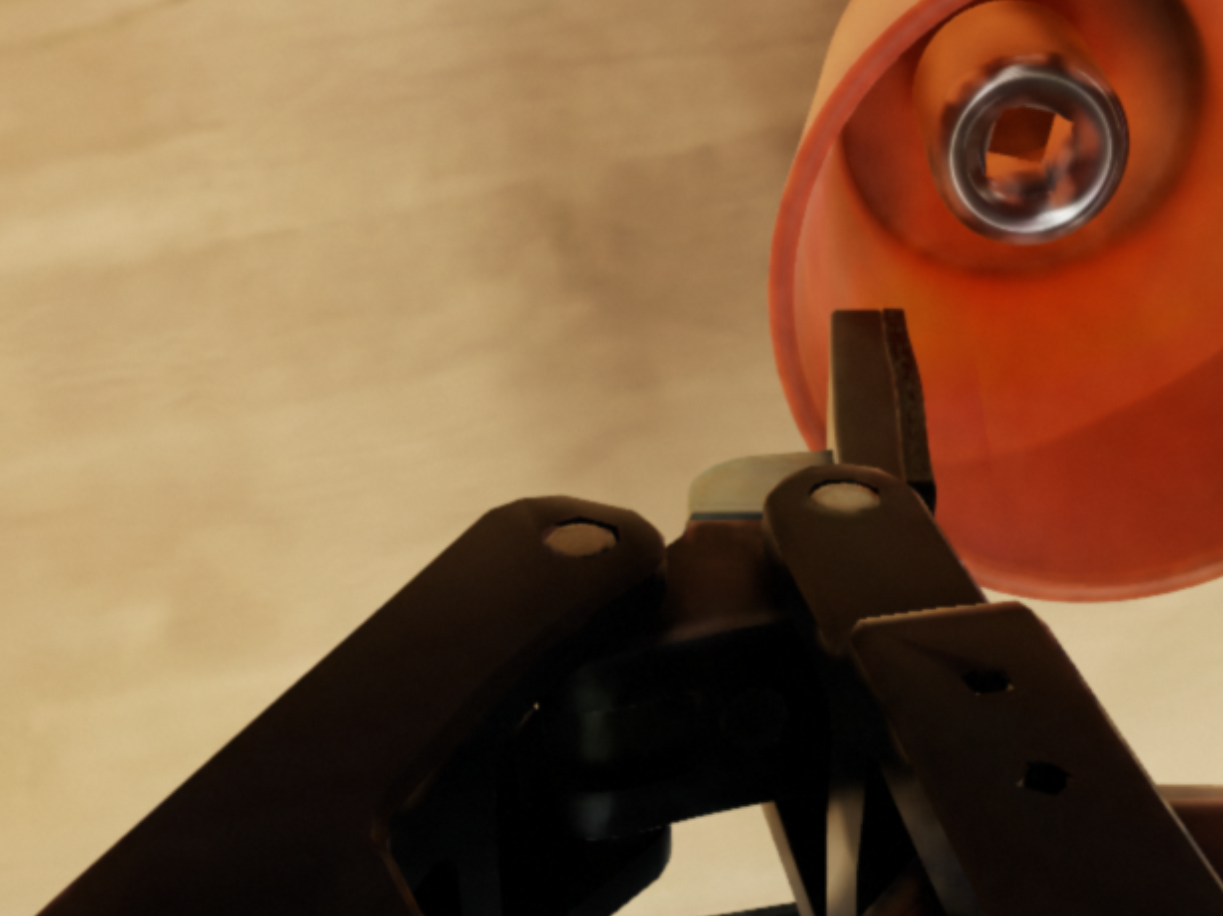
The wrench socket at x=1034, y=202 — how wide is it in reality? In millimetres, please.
26
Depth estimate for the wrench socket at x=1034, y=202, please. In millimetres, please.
243
